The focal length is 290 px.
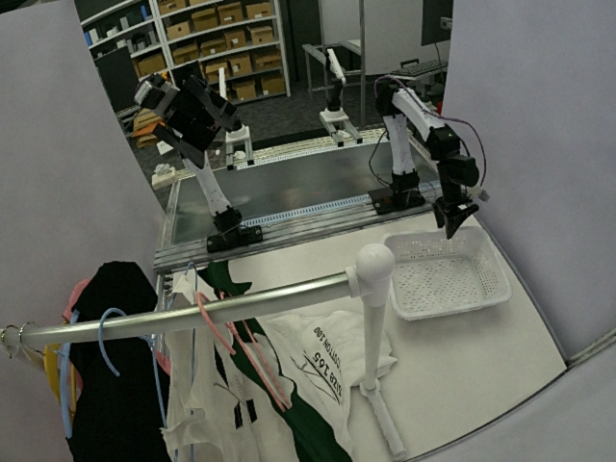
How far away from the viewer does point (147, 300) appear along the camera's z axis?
0.541 meters

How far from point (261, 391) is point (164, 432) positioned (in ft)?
1.343

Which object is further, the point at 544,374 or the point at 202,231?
the point at 202,231

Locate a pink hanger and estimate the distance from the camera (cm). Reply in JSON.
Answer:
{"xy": [255, 366], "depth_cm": 28.5}

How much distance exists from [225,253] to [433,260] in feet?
2.245

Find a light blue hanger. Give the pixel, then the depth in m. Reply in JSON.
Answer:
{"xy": [67, 429], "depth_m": 0.212}

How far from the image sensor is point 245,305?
0.211 meters

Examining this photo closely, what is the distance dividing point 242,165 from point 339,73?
0.631 metres

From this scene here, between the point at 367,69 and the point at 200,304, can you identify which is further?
the point at 367,69

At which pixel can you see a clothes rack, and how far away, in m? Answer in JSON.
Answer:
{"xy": [373, 258], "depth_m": 0.197}

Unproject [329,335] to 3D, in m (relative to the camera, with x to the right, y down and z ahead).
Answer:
(0.055, 0.265, 0.700)

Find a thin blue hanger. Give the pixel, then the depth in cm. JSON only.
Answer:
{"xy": [157, 382], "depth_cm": 27.1}

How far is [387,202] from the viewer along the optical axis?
1009 mm

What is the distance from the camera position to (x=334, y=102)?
138.0 cm

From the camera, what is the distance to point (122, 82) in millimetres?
791

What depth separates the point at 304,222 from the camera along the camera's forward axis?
100.6cm

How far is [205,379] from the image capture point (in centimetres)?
38.9

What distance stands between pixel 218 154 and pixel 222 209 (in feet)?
2.060

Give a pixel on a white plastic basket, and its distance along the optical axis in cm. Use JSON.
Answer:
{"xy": [475, 236], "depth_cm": 79.3}

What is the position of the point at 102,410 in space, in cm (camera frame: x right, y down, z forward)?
(-29.1, 25.4, 27.9)

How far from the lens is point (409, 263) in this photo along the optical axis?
0.855 m

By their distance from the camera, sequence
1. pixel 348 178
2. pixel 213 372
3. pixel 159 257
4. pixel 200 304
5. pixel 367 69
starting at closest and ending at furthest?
pixel 200 304, pixel 213 372, pixel 159 257, pixel 348 178, pixel 367 69
